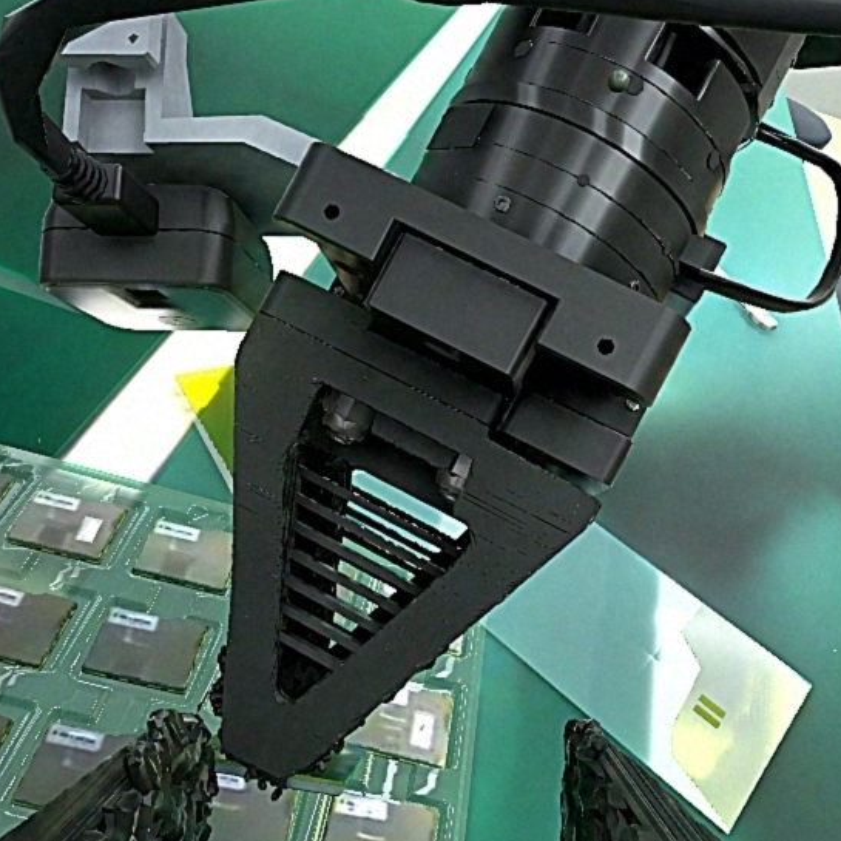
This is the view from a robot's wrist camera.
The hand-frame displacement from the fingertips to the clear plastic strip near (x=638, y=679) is 0.079 m right, 0.120 m down and 0.166 m forward.
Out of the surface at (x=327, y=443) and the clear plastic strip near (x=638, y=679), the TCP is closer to the surface at (x=327, y=443).
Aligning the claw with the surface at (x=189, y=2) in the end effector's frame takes 0.023 m left and 0.081 m up.
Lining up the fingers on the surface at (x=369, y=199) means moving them 0.004 m left and 0.056 m up.
